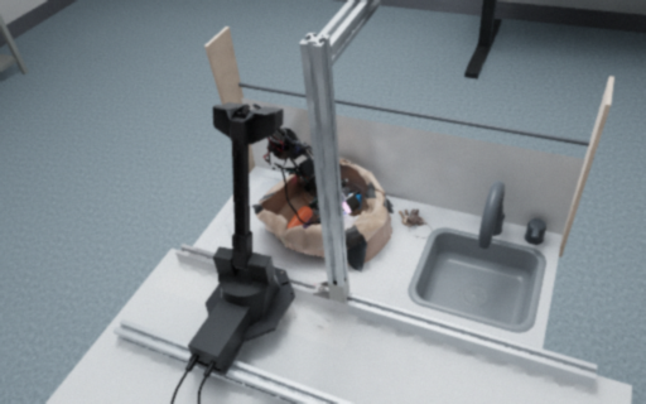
[request] I want to know how far the tap knob at column 538, row 227 is from the point at column 289, row 178. Measure in cm.
[reply] Somewhere around 52 centimetres.
[request] I want to know how far the point at column 425, row 350 is from the point at column 550, row 149. Measure in cm.
[reply] Somewhere around 179 centimetres.
[request] I want to know how far the point at column 645, row 188 is from the point at column 71, row 169. Measure in cm.
[reply] Somewhere around 253 centimetres.
[request] I want to know how far the point at column 423, row 134 is from the point at column 41, row 335. Measure in cm.
[reply] Somewhere around 159 centimetres.
[request] how far away is the point at column 425, row 350 from the camera in this shot
Measure in cm.
[reply] The depth is 101 centimetres.
[request] How far is the tap knob at column 538, row 227 from me, looking through this camera? Measure in cm.
[reply] 112 centimetres from the camera.
[request] Give me the range from the camera to the point at column 645, row 188. Measure in cm.
[reply] Estimated at 228 centimetres.
